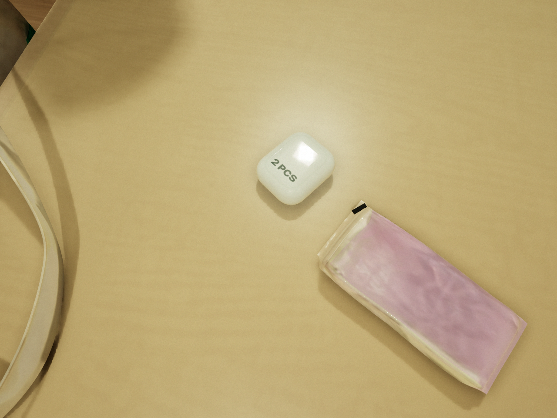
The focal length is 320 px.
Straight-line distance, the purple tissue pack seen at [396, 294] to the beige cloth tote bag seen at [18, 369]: 21.9 cm.
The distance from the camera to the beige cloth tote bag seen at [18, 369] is 18.0 cm.
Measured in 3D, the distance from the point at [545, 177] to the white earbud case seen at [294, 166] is 19.0 cm.
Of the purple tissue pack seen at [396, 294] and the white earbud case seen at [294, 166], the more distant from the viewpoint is the white earbud case.
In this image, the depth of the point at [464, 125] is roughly 26.3 cm.
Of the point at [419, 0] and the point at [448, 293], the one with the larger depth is the point at [419, 0].
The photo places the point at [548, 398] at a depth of 19.0 cm.
